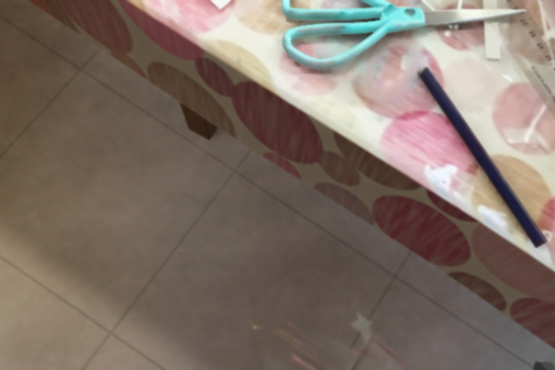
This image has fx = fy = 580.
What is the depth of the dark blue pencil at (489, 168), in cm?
36.6
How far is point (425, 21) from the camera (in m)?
0.387
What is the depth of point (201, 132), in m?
1.141
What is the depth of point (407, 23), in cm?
38.0
